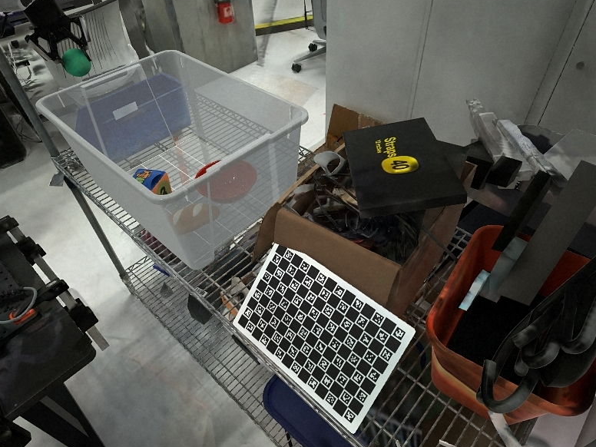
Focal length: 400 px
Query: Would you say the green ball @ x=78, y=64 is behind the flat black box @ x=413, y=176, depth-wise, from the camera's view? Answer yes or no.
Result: Yes.
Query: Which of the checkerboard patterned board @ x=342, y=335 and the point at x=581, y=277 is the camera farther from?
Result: The checkerboard patterned board @ x=342, y=335.
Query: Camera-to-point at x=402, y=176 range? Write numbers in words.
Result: Six hundred eighty-two millimetres.
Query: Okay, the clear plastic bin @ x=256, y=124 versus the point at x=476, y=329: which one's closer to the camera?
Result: The point at x=476, y=329.
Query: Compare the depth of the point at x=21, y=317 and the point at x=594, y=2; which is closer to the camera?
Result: The point at x=21, y=317.
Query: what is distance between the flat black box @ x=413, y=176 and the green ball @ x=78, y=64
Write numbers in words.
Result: Eight hundred seventy-four millimetres.
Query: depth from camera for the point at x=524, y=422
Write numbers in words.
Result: Nine hundred ninety-eight millimetres.
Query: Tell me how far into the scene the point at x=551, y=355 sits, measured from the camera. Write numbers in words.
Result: Four hundred fourteen millimetres.
